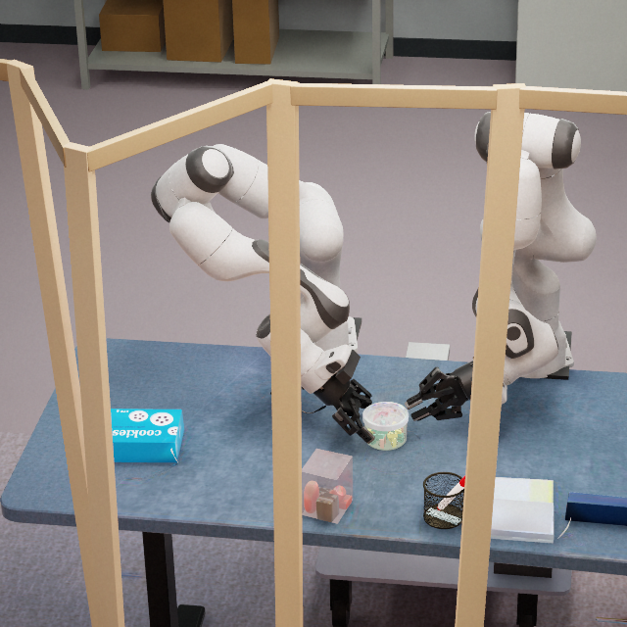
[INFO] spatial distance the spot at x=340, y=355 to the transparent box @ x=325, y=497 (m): 0.34
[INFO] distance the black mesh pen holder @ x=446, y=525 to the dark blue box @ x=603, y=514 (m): 0.32
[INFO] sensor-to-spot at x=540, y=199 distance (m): 3.87
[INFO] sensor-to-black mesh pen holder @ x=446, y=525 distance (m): 3.81
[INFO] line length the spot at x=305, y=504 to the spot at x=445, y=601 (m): 1.08
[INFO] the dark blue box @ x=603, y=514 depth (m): 3.79
